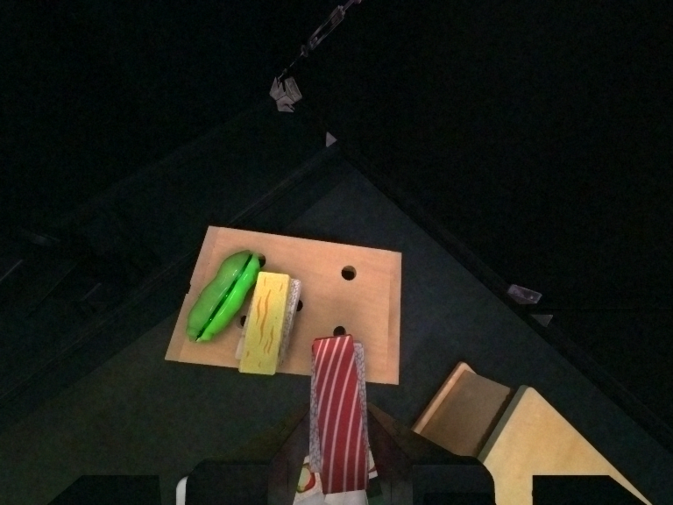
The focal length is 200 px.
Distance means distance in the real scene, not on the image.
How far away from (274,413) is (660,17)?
1.580ft

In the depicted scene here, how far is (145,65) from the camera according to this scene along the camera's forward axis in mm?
251

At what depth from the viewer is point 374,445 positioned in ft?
0.358

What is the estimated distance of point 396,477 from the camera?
0.082 metres

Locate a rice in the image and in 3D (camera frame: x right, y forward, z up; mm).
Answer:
[293, 291], at (-38, 173, -34)

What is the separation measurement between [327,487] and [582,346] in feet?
1.508

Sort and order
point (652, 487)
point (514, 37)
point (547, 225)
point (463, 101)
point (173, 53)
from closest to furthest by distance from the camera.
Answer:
point (514, 37) → point (463, 101) → point (547, 225) → point (173, 53) → point (652, 487)

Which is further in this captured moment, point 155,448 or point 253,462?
point 155,448

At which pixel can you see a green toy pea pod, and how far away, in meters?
(249, 267), 0.174 meters

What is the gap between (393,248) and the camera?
35.2 centimetres

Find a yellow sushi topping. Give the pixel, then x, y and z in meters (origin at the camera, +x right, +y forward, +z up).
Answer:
(272, 323), at (-0.050, 0.154, -0.055)

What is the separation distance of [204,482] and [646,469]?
0.597 m

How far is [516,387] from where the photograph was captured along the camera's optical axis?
1.000 feet

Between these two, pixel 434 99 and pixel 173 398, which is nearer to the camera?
pixel 434 99

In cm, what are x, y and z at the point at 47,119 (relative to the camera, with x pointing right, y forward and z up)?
(-36.2, 24.6, 16.7)

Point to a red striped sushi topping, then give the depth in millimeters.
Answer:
(332,408), 116 millimeters

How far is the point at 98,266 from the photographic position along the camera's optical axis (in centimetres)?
24.1

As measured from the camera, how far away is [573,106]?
16.3cm

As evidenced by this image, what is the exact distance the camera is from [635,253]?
0.196 metres

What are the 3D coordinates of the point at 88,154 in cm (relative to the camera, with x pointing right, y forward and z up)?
(-37.9, 30.0, 14.9)

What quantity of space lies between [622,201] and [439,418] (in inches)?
12.11
